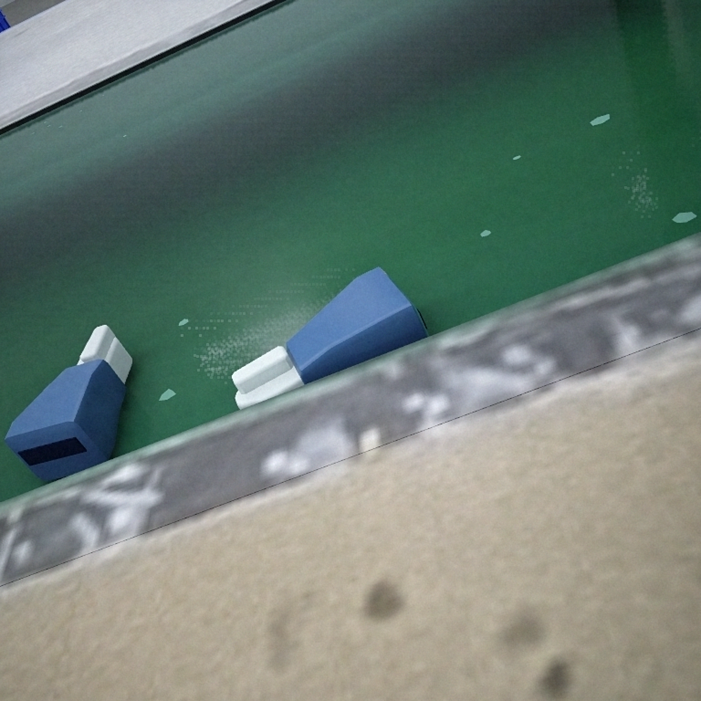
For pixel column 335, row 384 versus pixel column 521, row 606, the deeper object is pixel column 335, row 384.
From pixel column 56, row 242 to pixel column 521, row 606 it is 30.1 cm.
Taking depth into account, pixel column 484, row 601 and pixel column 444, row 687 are 1.6 cm apart.
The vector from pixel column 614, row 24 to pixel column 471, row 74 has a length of 5.6 cm.
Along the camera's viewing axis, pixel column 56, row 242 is 37.3 cm out.
